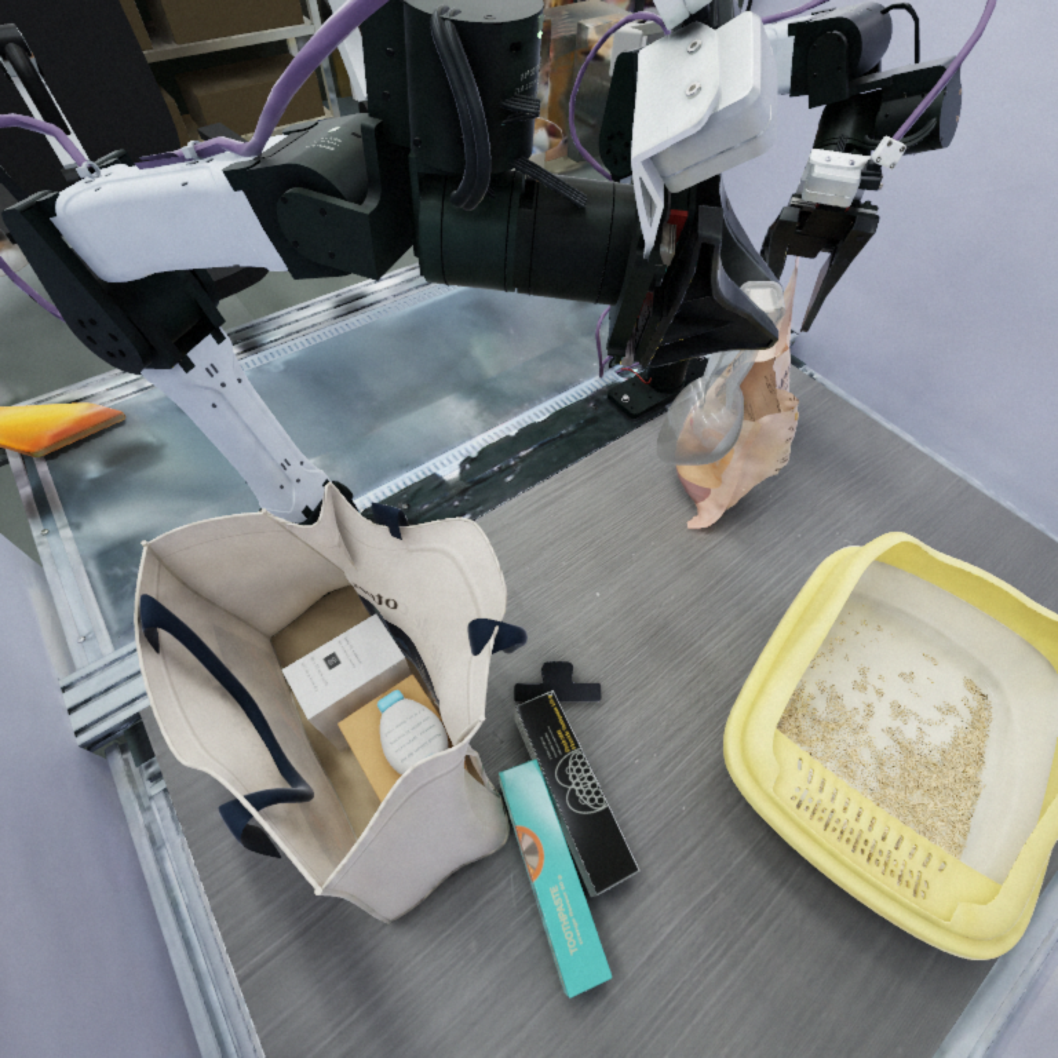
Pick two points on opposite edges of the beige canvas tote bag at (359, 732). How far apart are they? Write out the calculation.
Physical size ≈ 36.3 cm
Opposite edges: (289, 522), (417, 904)
Size in pixels = √((417 − 289)² + (904 − 522)²) = 403 px
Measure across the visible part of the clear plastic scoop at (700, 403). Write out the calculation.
Physical size ≈ 5.2 cm
Opposite edges: (675, 398), (743, 413)
Size in pixels = √((743 − 675)² + (413 − 398)²) = 70 px
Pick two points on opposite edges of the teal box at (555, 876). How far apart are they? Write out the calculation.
Physical size ≈ 4.2 cm
Opposite edges: (531, 885), (575, 870)
Size in pixels = √((575 − 531)² + (885 − 870)²) = 46 px
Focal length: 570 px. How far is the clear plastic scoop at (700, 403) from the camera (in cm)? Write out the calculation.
Distance from the camera = focal length × physical size ÷ size in pixels = 570 × 5.2 ÷ 70 = 42.3 cm
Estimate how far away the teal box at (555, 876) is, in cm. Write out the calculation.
Distance from the camera = focal length × physical size ÷ size in pixels = 570 × 4.2 ÷ 46 = 52.0 cm
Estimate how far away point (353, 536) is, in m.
0.520
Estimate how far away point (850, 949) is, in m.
0.532
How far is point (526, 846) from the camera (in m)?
0.530
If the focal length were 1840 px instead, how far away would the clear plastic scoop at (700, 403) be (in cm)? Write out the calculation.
Distance from the camera = focal length × physical size ÷ size in pixels = 1840 × 5.2 ÷ 70 = 136.7 cm
